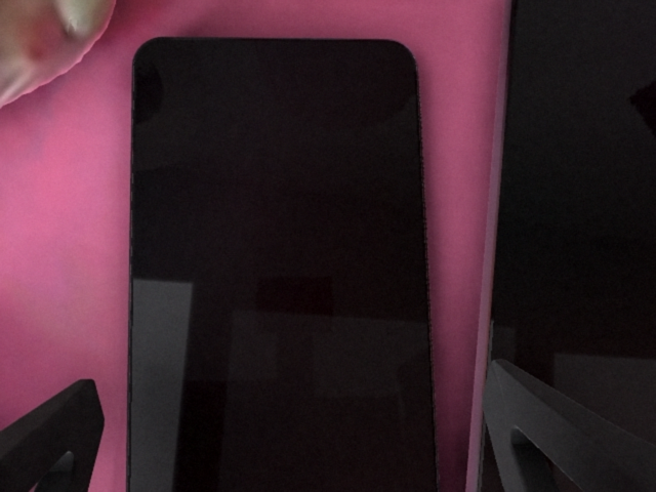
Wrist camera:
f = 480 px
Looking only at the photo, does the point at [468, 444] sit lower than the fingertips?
Yes.
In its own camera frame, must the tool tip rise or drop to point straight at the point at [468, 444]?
Nudge it down.
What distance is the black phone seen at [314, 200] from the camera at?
0.132 m, roughly.
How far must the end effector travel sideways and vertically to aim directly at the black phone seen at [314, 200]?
Jog 0.006 m to the right and 0.030 m up.
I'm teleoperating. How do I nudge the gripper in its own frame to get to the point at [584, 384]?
In the gripper's frame, the offset from the fingertips to the point at [584, 384] is 0.078 m to the right, 0.014 m down and 0.011 m forward.
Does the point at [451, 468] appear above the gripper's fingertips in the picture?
No.
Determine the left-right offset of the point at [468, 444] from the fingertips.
Probably 0.048 m to the right.
